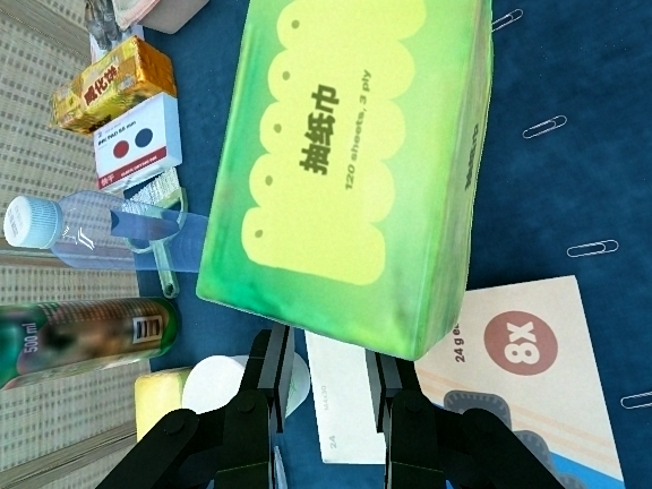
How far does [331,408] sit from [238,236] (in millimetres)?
152

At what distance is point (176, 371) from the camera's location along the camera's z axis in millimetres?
334

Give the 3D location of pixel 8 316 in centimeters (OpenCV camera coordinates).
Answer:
(-23.5, 5.3, 24.9)

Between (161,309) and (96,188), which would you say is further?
(96,188)

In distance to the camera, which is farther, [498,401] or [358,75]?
[498,401]

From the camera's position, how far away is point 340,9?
12.2cm

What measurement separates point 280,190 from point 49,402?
100.2 centimetres

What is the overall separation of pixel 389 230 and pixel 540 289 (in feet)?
0.449

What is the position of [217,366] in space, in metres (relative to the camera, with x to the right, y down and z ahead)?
(-0.085, 0.096, 0.265)

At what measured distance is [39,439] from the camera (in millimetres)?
763

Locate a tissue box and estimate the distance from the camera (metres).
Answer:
(316, 185), 0.115 metres

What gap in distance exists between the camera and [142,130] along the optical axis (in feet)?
1.323

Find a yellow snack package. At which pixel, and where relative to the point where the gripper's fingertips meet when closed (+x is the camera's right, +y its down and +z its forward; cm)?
[104, 88], offset (-26.4, -22.6, 26.3)

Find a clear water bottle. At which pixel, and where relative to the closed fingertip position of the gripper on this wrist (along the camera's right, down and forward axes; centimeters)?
(128,231), offset (-14.2, -5.0, 10.3)

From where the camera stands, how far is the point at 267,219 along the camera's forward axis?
0.404ft

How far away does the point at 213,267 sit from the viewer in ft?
0.434

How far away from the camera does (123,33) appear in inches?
18.02

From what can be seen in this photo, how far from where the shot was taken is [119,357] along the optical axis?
0.314 m

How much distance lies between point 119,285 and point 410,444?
1108 millimetres

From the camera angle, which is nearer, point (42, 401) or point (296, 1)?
point (296, 1)
